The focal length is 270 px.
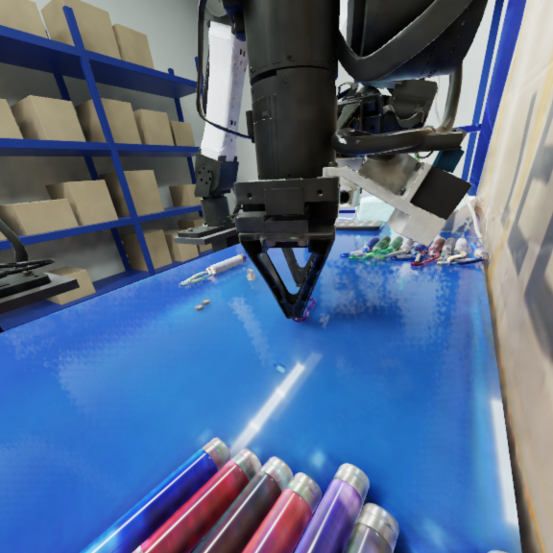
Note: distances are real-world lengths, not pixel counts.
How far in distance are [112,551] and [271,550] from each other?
0.051 meters

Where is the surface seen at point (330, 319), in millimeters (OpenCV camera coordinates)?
(47, 40, 223)

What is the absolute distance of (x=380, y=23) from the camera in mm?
156

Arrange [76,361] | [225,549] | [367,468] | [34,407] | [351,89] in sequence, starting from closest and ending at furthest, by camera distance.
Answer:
[225,549]
[367,468]
[34,407]
[76,361]
[351,89]

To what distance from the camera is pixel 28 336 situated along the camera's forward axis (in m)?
0.247

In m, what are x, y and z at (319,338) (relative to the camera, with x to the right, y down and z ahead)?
(0.033, 0.050, 0.197)

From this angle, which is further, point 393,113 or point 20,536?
point 393,113

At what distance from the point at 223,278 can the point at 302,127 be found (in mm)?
217

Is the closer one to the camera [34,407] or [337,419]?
[337,419]

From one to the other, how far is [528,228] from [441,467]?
16.3 centimetres

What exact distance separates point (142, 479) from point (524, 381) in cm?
17.5

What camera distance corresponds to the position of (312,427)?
12.2 centimetres

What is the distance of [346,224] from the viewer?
58.1 cm

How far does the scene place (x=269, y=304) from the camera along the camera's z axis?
0.858 feet

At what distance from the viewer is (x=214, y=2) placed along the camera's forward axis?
0.469m

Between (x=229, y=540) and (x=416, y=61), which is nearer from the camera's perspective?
(x=229, y=540)

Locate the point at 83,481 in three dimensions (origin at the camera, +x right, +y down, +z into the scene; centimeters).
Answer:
(-8.5, 9.2, 10.8)

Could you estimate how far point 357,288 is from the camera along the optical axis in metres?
0.278

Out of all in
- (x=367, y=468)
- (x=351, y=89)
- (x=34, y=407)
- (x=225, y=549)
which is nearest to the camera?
(x=225, y=549)

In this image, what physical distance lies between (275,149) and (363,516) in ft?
0.627

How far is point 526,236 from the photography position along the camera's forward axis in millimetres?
173

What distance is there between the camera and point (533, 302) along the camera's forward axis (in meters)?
0.124
